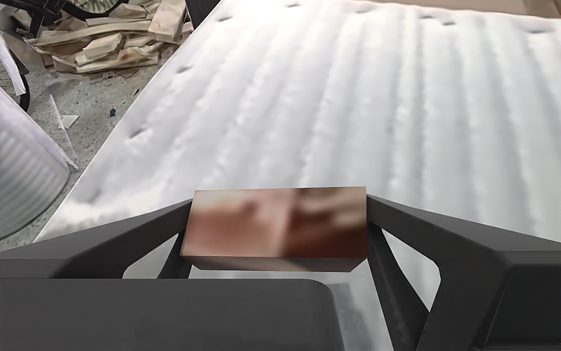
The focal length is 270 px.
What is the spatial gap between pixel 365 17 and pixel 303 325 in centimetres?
37.7

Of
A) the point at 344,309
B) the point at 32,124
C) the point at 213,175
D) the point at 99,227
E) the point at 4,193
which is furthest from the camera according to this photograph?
the point at 32,124

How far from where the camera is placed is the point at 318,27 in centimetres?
32.0

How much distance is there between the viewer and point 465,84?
9.94 inches

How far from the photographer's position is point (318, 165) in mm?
212

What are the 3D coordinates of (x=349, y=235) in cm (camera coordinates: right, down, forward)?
(2.8, 2.4, 10.7)

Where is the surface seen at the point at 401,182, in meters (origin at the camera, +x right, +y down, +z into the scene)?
(0.091, 0.005, 0.202)

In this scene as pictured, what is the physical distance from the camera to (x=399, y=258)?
172 millimetres

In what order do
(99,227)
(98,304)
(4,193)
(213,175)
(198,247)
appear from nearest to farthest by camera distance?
(98,304), (99,227), (198,247), (213,175), (4,193)

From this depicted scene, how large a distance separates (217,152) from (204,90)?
0.079 m

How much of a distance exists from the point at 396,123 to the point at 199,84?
7.53 inches

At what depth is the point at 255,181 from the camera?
0.206 metres

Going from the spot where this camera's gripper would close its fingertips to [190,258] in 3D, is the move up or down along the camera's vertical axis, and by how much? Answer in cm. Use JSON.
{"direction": "down", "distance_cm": 1.8}

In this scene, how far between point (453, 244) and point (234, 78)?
0.253m

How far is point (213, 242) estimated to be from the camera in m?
0.106

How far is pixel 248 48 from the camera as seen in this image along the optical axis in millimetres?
301

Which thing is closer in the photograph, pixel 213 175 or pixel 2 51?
pixel 213 175

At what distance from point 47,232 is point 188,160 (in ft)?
0.375

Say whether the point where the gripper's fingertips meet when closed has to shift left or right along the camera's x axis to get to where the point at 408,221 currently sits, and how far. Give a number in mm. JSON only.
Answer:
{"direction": "right", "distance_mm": 39}

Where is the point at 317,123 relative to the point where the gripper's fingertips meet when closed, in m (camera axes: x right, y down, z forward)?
(0.033, -0.060, 0.105)

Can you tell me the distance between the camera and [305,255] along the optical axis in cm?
10.3

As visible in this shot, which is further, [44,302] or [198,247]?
[198,247]

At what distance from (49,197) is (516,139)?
187.3 cm

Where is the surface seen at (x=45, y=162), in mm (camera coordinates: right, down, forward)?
(-1218, -69, 1396)

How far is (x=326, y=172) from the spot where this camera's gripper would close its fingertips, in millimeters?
89

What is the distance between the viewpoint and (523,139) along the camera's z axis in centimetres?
21.5

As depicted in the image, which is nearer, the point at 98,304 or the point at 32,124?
the point at 98,304
